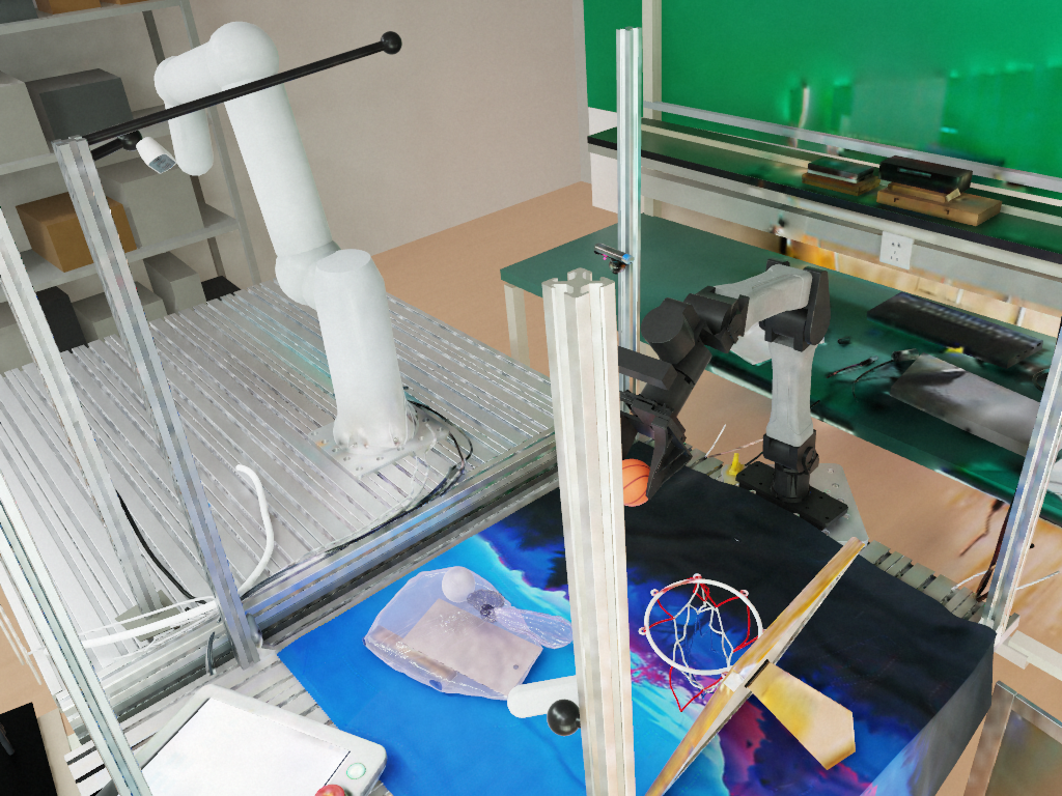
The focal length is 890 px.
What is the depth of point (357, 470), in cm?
170.1
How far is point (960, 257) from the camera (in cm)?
210.3
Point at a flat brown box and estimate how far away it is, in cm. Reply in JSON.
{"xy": [870, 182], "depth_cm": 209.7}
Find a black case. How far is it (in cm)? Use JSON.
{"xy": [851, 172], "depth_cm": 209.0}
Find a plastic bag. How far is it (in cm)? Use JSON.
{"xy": [422, 625], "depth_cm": 137.7}
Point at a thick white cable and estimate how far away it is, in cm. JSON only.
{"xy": [271, 533], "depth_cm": 153.3}
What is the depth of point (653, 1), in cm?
259.1
